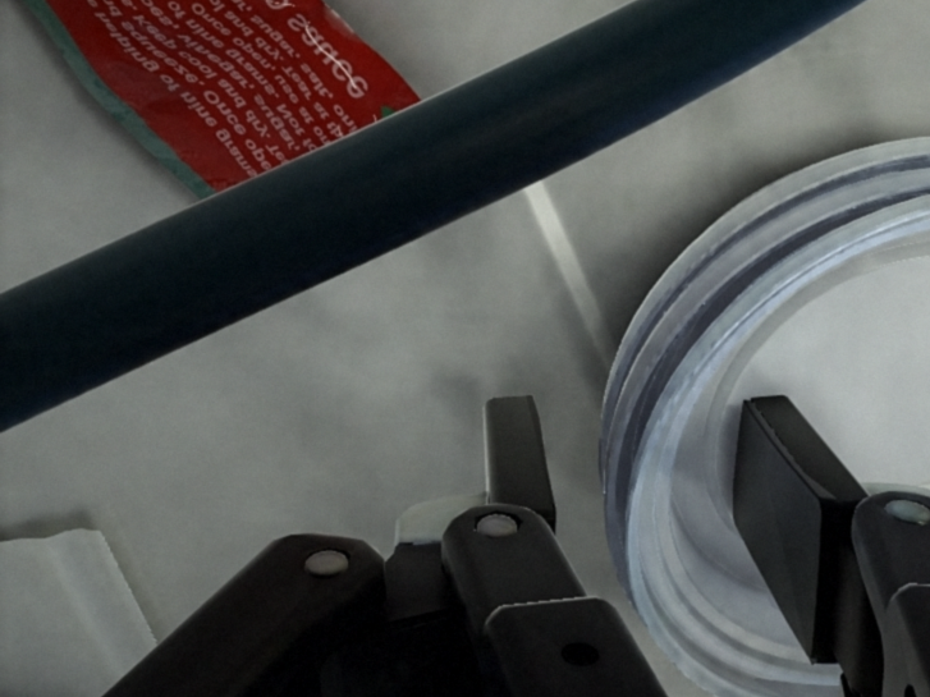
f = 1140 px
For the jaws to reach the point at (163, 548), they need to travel 7.8 centimetres to the left, 3.0 centimetres down and 2.7 centimetres forward.
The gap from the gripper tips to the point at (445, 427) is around 3.5 centimetres.
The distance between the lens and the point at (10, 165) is 16.5 centimetres.
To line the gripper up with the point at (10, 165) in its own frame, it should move 9.1 centimetres to the left and 4.3 centimetres up.
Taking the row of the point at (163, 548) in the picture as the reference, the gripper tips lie above it.
